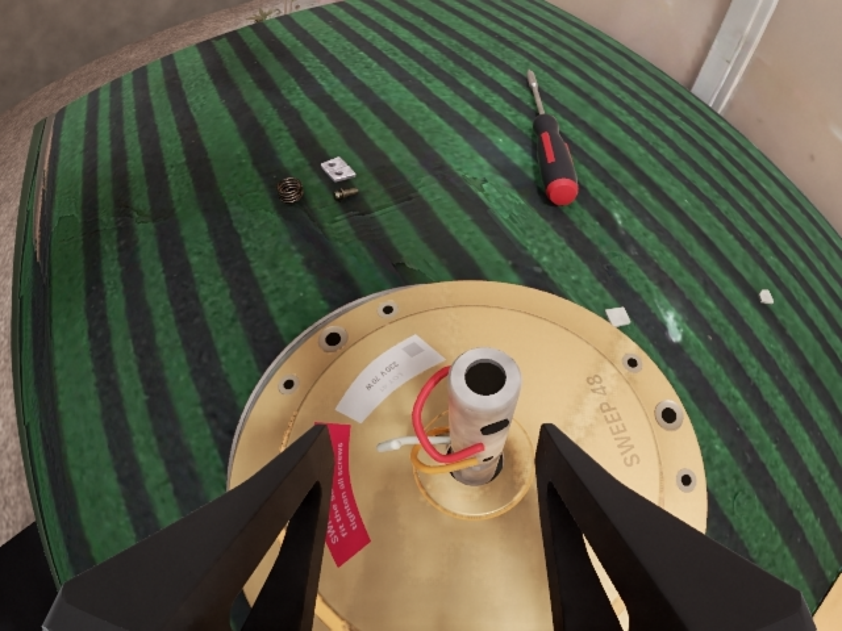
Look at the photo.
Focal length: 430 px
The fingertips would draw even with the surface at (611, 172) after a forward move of 28.9 centimetres.
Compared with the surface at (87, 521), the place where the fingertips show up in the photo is higher.
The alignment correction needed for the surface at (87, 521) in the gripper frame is 20.3 centimetres left and 11.5 centimetres down.
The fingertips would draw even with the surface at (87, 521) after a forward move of 1.6 centimetres.
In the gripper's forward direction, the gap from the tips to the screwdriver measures 23.5 centimetres.
